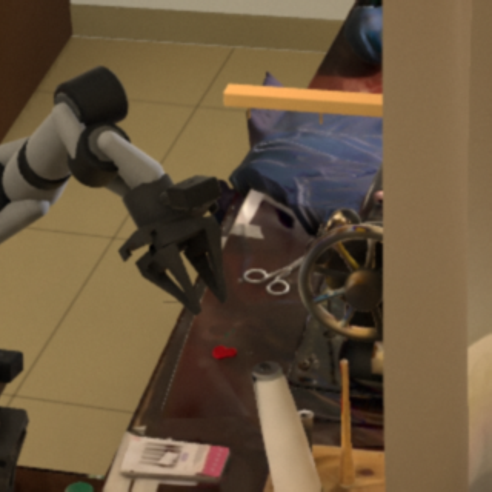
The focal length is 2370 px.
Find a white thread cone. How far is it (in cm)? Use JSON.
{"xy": [286, 455], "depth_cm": 230.7}
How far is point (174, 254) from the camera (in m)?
2.452
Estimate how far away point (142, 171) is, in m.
2.475
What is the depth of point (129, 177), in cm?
247.9
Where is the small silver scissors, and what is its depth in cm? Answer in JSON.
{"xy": [288, 271], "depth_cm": 267.5}
